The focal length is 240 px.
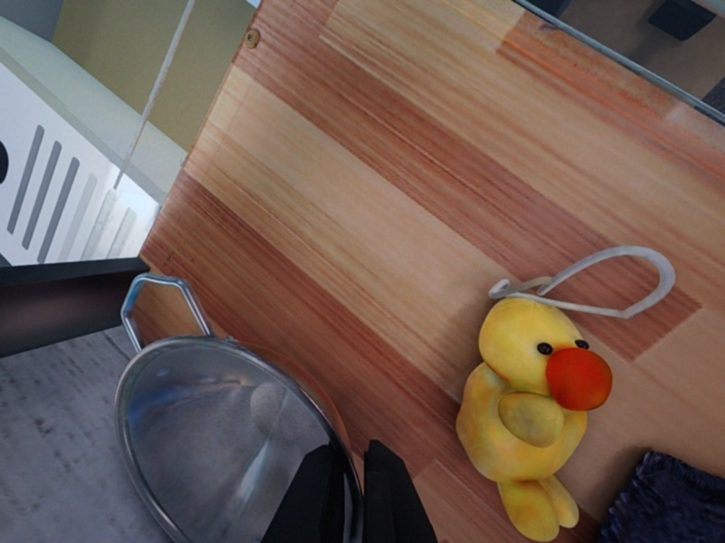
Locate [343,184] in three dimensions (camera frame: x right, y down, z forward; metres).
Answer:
(-0.009, -0.041, 0.112)

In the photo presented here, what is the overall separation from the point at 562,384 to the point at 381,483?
0.056 meters

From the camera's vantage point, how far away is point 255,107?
11.9 cm

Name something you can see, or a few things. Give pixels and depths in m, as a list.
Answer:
- yellow plush toy (517, 442): 0.078 m

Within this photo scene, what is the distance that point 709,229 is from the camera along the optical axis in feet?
0.273

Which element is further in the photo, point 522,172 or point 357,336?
point 357,336

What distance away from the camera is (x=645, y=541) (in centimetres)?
8.5

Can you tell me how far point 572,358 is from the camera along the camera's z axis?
0.065 meters

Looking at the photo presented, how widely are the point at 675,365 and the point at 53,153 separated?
13.40 inches

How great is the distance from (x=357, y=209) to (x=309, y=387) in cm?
7.6

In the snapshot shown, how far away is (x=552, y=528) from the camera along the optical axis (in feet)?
0.238

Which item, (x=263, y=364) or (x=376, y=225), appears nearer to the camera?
(x=263, y=364)

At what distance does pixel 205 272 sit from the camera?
13.7 centimetres

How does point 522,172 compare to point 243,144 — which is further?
point 243,144

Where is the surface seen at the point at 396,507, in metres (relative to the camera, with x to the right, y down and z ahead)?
(0.008, 0.059, 0.061)

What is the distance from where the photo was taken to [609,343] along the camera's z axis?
94mm

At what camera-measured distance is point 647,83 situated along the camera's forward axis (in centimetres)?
8.3

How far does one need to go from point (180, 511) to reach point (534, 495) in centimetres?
13.3
